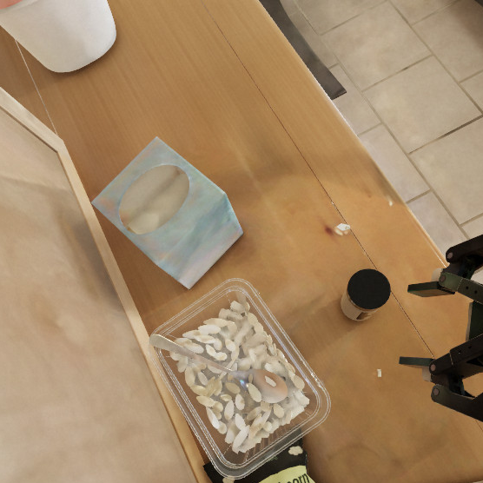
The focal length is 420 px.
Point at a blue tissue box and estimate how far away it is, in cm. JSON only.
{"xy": [185, 241], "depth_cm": 46.2}
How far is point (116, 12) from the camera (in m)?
0.71
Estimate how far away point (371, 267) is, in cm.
54.3
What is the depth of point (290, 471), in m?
0.47
